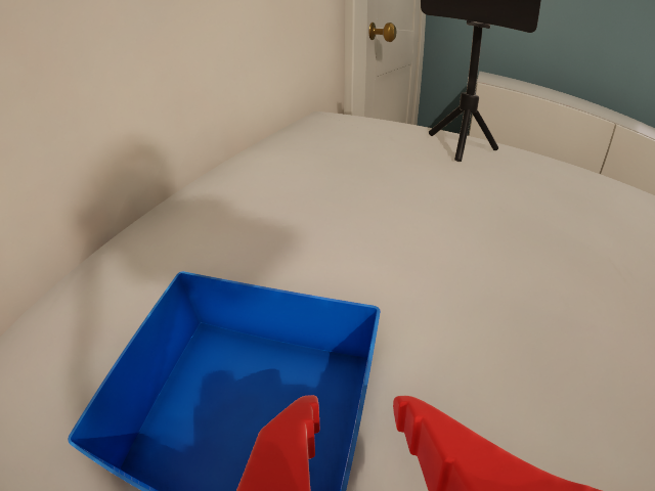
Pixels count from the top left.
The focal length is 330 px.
Q1. Please estimate how far the surface at (x=121, y=144) lies ahead of the gripper tips along its pointing axis.
A. 75.2 cm
B. 16.8 cm
C. 35.5 cm
A1. B.

Q2. Please estimate how far the surface at (x=10, y=61) lies ahead of the gripper tips along its pointing axis.
A. 2.3 cm
B. 4.9 cm
C. 10.6 cm
A2. B.

Q3. Please estimate how far the surface at (x=102, y=31) lies ahead of the gripper tips along its pointing axis.
A. 5.3 cm
B. 11.3 cm
A3. B.

